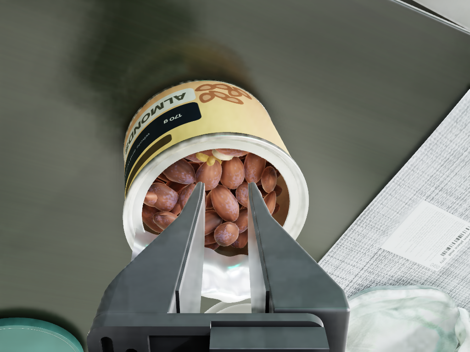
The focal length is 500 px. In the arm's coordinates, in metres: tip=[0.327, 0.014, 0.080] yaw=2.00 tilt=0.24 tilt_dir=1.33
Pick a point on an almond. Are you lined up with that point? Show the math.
Almond: at (211, 172)
Spot straight below the gripper: (213, 154)
Error right in the image ≈ -0.002 m
Error up in the image ≈ -0.009 m
Image right, in the arm's axes = (cos(yaw), sin(yaw)) = (cos(2.00), sin(2.00)) = (-0.416, 0.909)
Image up, in the arm's axes = (-sin(yaw), cos(yaw)) = (-0.909, -0.416)
Move = error right × image right + error up × image up = -0.002 × (-0.416, 0.909) + (-0.009) × (-0.909, -0.416) = (0.009, 0.002) m
Target = tip + move = (0.327, 0.014) + (0.009, 0.002) = (0.336, 0.016) m
Distance to move = √(0.009² + 0.002²) = 0.009 m
Lined up (within 0.02 m)? 0.009 < 0.02, so yes
